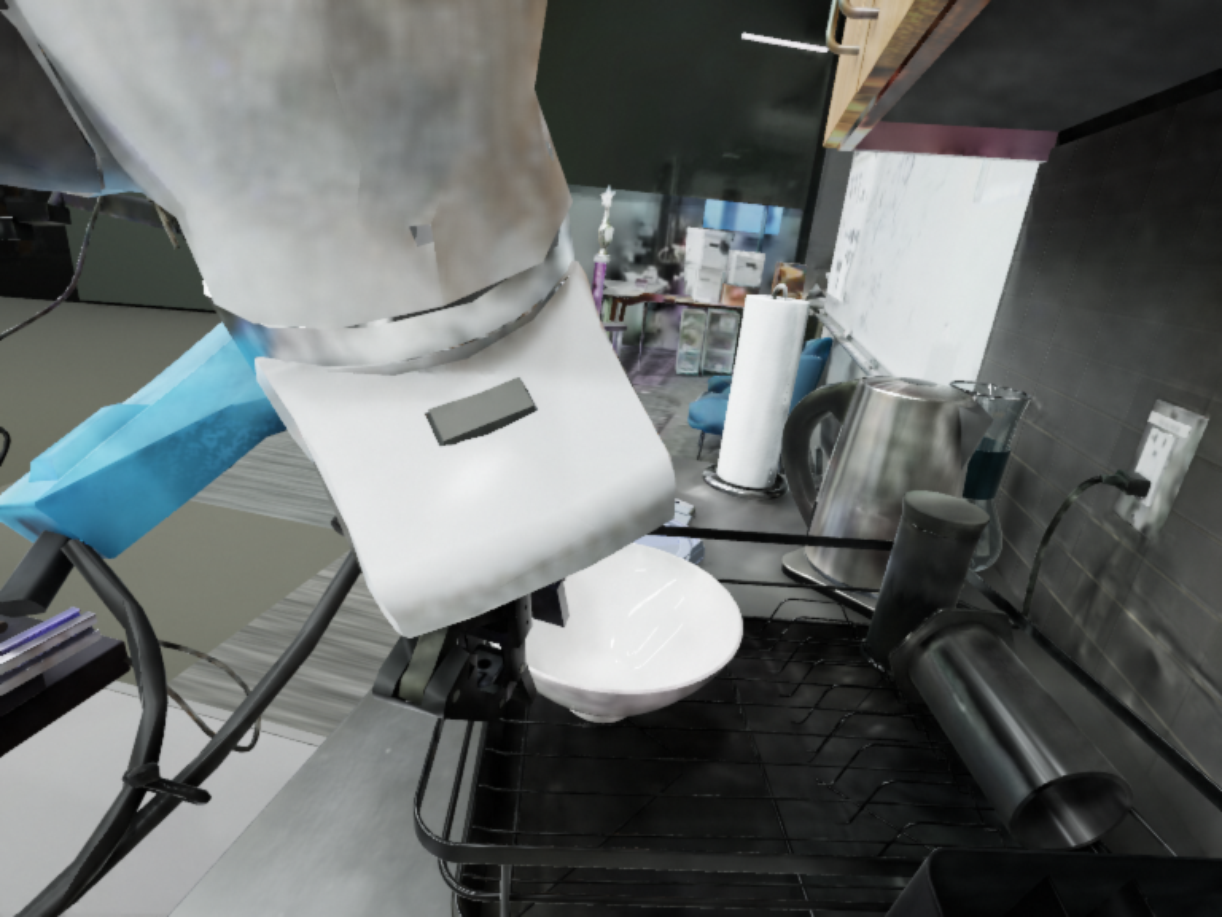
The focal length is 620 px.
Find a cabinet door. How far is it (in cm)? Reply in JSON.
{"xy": [901, 34], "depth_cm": 42.8}
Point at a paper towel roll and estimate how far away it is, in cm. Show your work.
Position in the image: (774, 352)
Endpoints: (732, 386), (792, 396)
Size in the image = √((792 - 732)² + (396 - 386)²) = 61 px
Real size ≈ 8.9 cm
Distance from the camera = focal length × real size / size in the image = 620 × 8.9 / 61 = 90.5 cm
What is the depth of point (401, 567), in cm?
11.1
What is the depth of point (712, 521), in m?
0.86
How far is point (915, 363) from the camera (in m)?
1.90
